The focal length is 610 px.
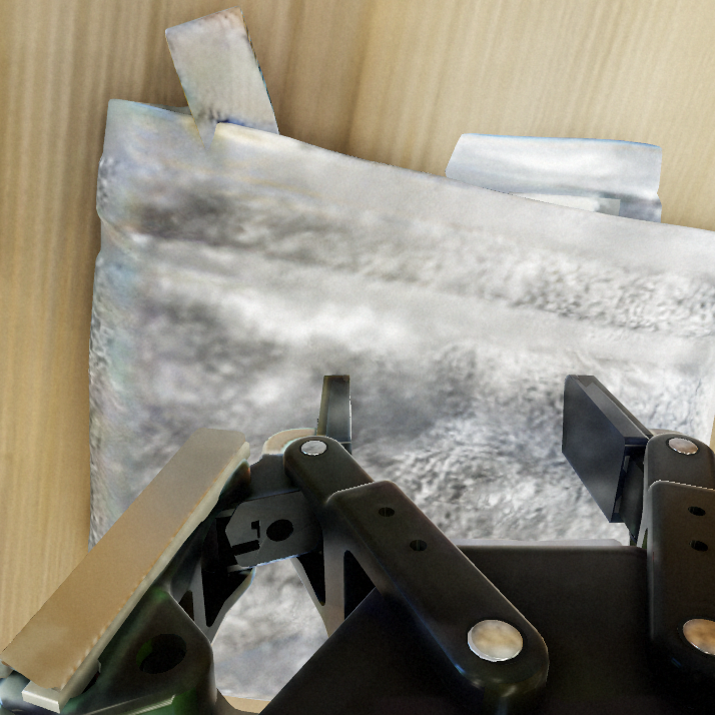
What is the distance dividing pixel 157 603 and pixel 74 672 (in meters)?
0.014

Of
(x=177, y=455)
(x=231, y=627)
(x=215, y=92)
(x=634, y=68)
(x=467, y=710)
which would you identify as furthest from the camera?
(x=231, y=627)

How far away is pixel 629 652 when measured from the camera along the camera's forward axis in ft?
0.254

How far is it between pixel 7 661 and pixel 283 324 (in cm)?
10.4

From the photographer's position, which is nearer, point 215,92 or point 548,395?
point 215,92

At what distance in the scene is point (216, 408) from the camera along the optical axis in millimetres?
162

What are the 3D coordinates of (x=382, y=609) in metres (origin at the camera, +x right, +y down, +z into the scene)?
(0.003, 0.035, 0.084)

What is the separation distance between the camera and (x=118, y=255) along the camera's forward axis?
0.152m

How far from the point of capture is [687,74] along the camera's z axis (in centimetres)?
16.1

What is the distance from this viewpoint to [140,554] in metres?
0.085

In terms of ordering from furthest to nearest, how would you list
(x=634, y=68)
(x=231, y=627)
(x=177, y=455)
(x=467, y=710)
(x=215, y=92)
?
(x=231, y=627)
(x=634, y=68)
(x=215, y=92)
(x=177, y=455)
(x=467, y=710)

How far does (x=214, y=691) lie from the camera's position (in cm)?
7.5

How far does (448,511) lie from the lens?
0.172 metres

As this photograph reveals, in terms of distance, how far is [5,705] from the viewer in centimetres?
6.6

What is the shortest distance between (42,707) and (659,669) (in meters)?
0.070

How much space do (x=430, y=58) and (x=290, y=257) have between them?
63mm

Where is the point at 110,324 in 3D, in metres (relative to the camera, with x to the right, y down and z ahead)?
(-0.063, -0.008, 0.155)

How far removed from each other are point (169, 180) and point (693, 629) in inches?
5.09

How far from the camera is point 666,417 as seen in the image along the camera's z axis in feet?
0.564

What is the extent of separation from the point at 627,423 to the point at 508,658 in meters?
0.083

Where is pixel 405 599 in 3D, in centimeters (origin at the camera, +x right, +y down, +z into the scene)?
(0.6, 3.1, 7.9)

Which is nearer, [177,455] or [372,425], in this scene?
[177,455]

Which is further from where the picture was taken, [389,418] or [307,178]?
[389,418]
